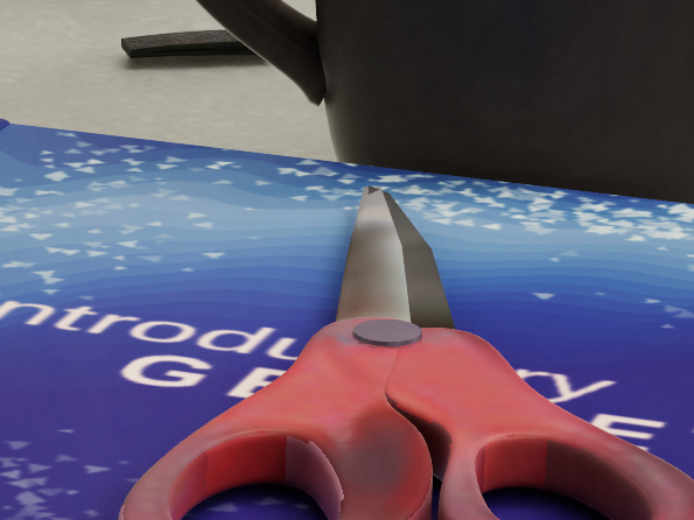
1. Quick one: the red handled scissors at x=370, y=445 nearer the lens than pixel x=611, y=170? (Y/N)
Y
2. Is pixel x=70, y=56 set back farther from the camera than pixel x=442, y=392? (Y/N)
Y
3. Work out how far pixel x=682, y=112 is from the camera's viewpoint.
770 millimeters
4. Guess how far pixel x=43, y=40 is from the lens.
916 millimeters
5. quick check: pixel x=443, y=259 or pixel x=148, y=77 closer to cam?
pixel x=443, y=259
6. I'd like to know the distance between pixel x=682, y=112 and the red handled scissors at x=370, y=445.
182 millimeters
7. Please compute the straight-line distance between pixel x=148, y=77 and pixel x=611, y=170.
150 millimeters
